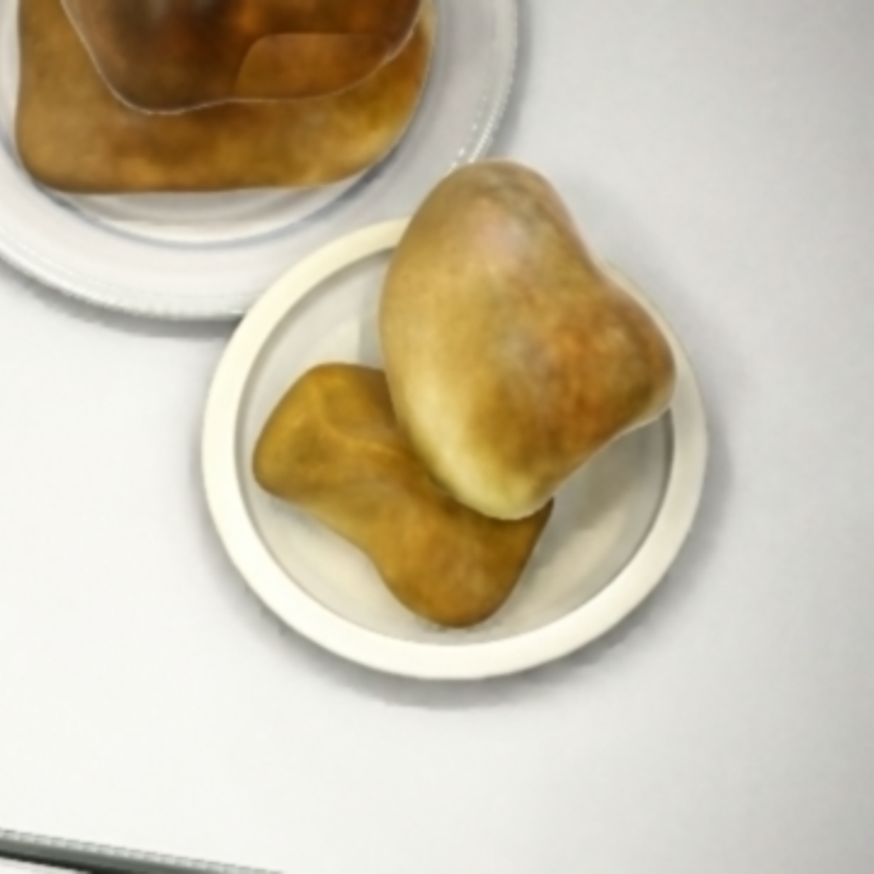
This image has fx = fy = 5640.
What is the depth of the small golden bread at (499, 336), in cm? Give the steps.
Physical size ≈ 7.4 cm
Edges: (395, 415), (601, 260)
Size in pixels = √((601 - 395)² + (415 - 260)²) = 258 px
Distance = focal length × physical size / size in pixels = 5640 × 7.4 / 258 = 161.8 cm
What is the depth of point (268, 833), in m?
1.63
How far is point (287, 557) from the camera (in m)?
1.66
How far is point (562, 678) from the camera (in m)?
1.65
